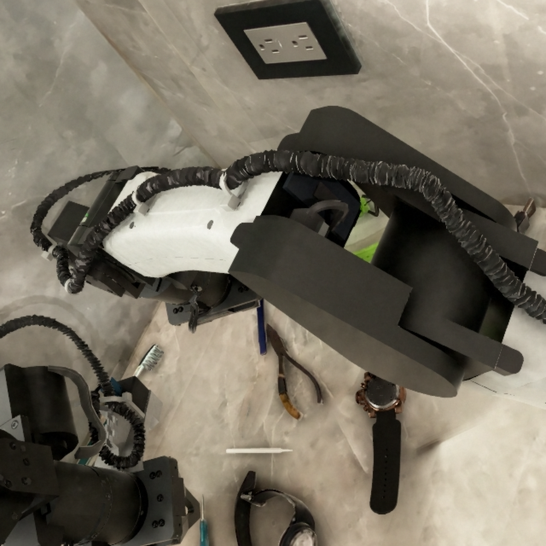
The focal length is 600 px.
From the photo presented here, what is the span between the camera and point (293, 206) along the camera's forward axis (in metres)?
0.286

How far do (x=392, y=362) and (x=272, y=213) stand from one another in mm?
89

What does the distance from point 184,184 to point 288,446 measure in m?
0.366

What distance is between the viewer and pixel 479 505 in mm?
497

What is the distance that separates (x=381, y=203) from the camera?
31.8 cm

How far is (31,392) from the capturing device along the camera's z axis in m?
0.452

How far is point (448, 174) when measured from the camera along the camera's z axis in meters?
0.281

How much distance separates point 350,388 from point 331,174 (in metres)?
0.384

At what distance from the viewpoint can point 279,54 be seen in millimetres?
542

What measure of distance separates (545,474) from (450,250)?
306mm

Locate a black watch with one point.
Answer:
[304, 525]

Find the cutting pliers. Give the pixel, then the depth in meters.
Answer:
(282, 392), 0.626 meters

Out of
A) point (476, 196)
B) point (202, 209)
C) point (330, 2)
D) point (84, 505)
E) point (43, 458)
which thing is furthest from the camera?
point (330, 2)

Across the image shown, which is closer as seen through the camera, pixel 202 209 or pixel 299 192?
pixel 299 192

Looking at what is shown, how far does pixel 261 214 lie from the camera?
274 millimetres

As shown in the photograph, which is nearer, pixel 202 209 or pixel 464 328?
pixel 464 328

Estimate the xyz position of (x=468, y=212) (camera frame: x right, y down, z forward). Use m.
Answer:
(0.093, -0.029, 0.282)

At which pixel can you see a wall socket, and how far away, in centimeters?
(315, 29), 49.5 centimeters

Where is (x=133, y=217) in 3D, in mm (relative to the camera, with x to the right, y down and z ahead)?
(-89, -36, 383)

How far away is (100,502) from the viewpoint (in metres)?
0.439
